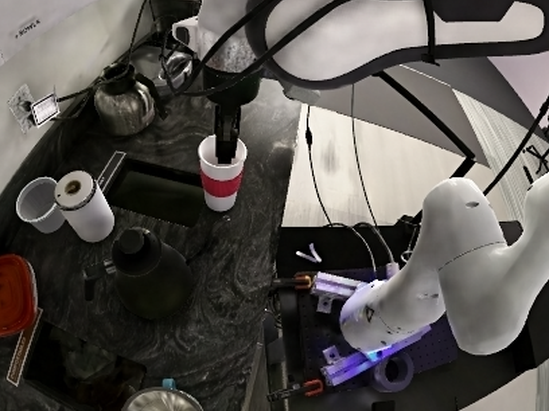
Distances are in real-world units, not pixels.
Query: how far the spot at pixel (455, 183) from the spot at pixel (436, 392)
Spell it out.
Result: six hundred six millimetres
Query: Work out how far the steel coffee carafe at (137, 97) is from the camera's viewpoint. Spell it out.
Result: six hundred forty-one millimetres
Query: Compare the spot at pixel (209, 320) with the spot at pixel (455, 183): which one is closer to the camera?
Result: the spot at pixel (455, 183)
